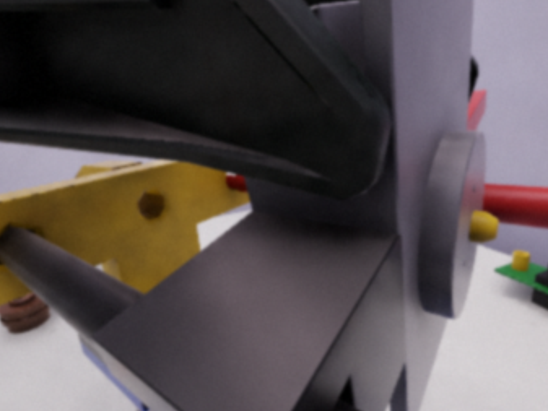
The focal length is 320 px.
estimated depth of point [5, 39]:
6 centimeters
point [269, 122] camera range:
4 centimeters
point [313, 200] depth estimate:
5 centimeters
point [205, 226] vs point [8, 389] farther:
point [205, 226]
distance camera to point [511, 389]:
23 centimeters
